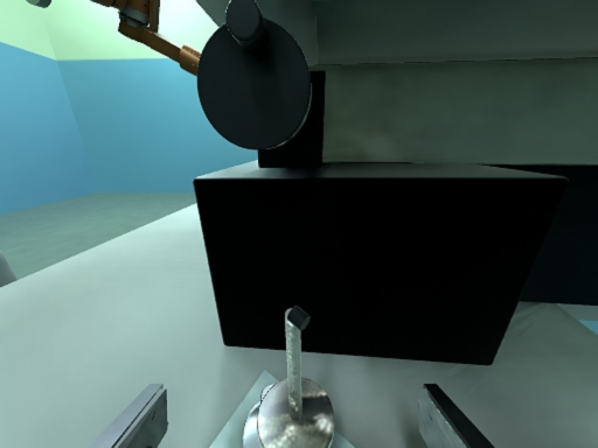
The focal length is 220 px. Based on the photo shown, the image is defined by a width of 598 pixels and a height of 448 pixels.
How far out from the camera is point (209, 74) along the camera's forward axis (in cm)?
9.4

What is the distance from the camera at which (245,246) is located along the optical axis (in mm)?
140

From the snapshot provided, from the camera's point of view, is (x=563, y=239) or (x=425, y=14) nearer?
(x=425, y=14)

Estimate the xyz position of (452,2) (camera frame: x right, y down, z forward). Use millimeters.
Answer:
(63, -91, 90)

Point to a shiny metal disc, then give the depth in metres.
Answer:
(307, 417), 0.099 metres

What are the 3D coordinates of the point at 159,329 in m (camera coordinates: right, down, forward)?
(-0.121, 0.092, 0.191)

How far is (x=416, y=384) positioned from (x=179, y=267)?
0.910 ft

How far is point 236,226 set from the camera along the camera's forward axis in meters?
0.136

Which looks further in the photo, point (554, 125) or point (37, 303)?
point (37, 303)

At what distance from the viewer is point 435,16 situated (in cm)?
10.0

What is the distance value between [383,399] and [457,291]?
3.25 inches

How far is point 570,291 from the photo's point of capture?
21.2 centimetres

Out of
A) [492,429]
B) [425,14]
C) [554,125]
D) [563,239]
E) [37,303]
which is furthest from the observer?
[37,303]

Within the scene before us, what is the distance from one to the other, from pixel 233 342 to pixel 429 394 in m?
0.142

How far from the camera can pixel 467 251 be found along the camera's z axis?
0.128 m

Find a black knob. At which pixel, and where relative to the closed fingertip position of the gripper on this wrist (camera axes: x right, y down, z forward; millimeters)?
(258, 96), offset (-15, -118, 21)

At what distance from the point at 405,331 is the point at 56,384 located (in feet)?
0.786

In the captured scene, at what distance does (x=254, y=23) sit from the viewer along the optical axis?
0.246 ft

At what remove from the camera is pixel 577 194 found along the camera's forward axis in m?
0.182
